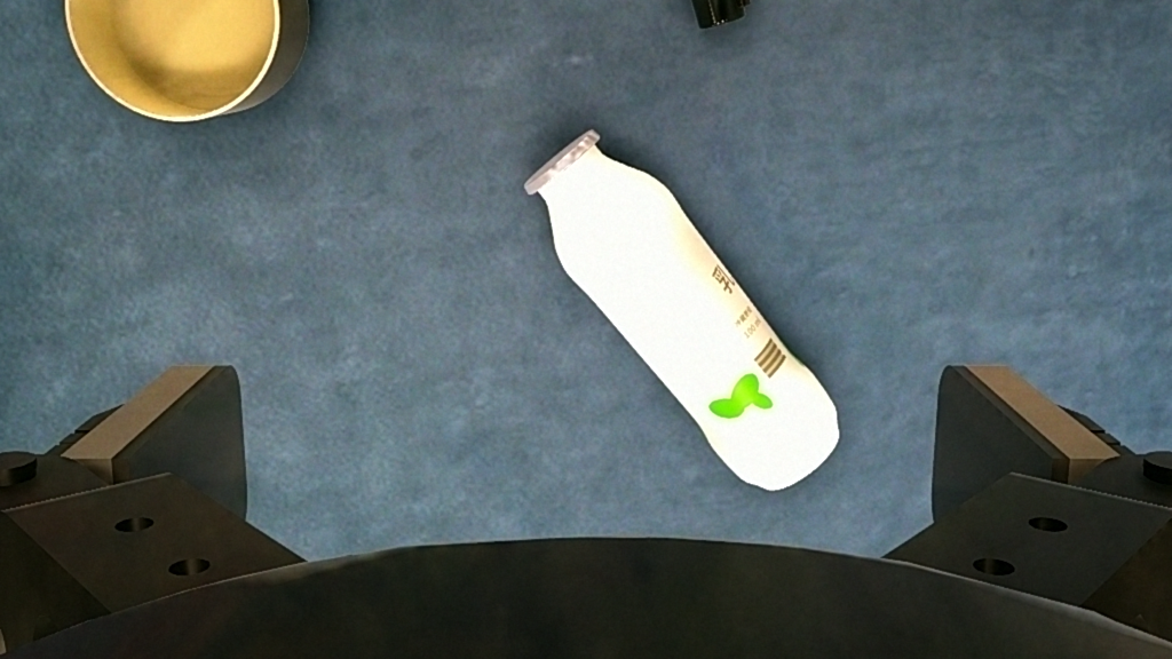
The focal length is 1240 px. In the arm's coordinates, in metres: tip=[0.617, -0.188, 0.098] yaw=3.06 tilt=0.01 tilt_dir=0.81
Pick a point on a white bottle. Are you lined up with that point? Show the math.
White bottle: pixel (750, 430)
Going straight down, the gripper lands at: (590, 208)
Error right in the picture ≈ 0.047 m
Error up in the picture ≈ -0.064 m
Picture right, in the arm's axes = (cos(yaw), sin(yaw)) = (cos(3.06), sin(3.06)) = (-0.997, 0.082)
Picture up, in the arm's axes = (-sin(yaw), cos(yaw)) = (-0.082, -0.997)
Move = error right × picture right + error up × picture up = 0.047 × (-0.997, 0.082) + (-0.064) × (-0.082, -0.997) = (-0.042, 0.068) m
New position = tip + move = (0.617, -0.188) + (-0.042, 0.068) = (0.575, -0.120) m
Distance to move = √((-0.042)² + 0.068²) = 0.080 m
Lined up (within 0.02 m)? 0.080 ≥ 0.02, so no
